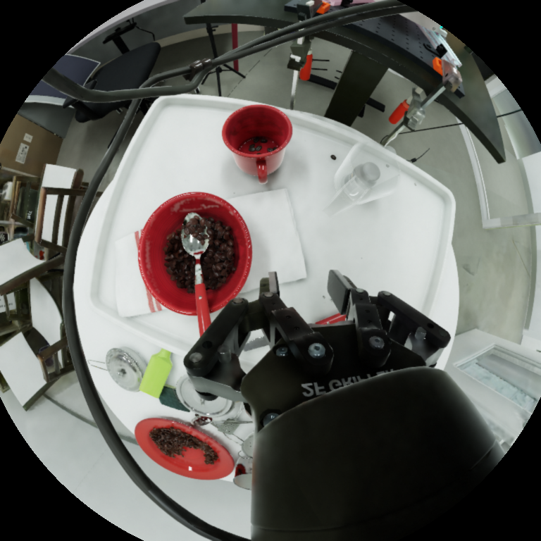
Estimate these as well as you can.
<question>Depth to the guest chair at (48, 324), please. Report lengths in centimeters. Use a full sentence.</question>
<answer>In this image, the depth of the guest chair at (48, 324) is roughly 66.1 centimeters.</answer>
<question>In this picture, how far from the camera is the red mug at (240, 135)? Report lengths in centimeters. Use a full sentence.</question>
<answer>The red mug at (240, 135) has a depth from the camera of 27.4 centimeters.</answer>
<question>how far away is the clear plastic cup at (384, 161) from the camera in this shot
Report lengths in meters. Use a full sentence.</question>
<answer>From where the picture was taken, the clear plastic cup at (384, 161) is about 0.242 meters away.</answer>
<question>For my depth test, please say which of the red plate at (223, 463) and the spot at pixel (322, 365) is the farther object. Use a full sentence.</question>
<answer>Between the red plate at (223, 463) and the spot at pixel (322, 365), the one lying at greater depth is the red plate at (223, 463).</answer>
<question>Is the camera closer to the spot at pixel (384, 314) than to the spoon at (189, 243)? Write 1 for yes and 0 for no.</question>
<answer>1</answer>
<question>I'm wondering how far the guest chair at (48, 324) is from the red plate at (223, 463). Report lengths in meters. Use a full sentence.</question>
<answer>The red plate at (223, 463) and the guest chair at (48, 324) are 1.241 meters apart.</answer>
